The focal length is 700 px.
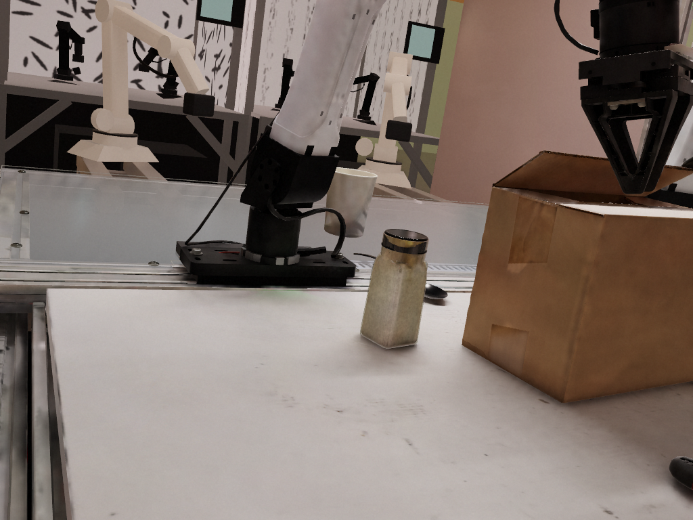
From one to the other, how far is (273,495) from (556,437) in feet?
0.776

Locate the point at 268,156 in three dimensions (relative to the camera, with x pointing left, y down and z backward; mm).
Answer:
(85, -112, -756)

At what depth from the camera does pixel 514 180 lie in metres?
0.647

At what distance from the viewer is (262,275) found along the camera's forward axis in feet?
2.577

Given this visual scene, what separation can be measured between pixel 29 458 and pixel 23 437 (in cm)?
3.9

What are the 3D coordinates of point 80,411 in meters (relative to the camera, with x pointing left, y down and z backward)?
(0.174, 0.099, -0.455)

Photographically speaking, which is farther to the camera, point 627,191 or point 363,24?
point 363,24

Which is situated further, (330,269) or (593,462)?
(330,269)

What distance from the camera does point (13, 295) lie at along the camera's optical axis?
68.3cm

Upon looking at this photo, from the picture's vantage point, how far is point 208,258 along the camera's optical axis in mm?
773

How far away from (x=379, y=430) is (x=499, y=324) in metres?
0.204

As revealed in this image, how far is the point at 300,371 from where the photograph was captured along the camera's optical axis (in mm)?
571

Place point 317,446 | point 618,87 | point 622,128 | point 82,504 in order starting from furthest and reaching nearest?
point 622,128
point 618,87
point 317,446
point 82,504

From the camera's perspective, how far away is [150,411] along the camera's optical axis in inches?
18.48

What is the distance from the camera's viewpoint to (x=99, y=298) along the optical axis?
2.192ft

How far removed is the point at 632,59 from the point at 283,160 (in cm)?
36.6

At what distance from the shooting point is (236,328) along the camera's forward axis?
64.5 centimetres
